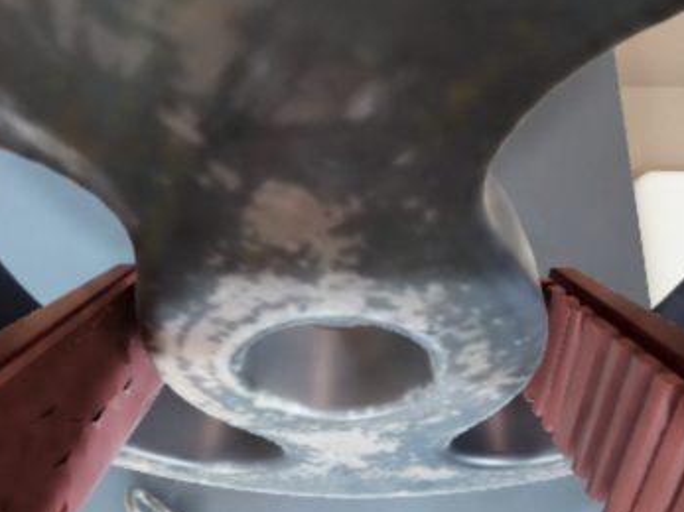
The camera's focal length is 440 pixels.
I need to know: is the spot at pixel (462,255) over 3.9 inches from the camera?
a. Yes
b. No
b. No
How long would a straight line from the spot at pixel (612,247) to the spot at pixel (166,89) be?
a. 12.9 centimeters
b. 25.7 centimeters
b. 25.7 centimeters
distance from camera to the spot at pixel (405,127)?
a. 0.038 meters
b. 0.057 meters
a. 0.038 meters
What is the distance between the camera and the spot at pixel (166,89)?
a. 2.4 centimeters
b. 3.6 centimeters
b. 3.6 centimeters
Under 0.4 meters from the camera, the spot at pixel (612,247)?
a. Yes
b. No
a. Yes
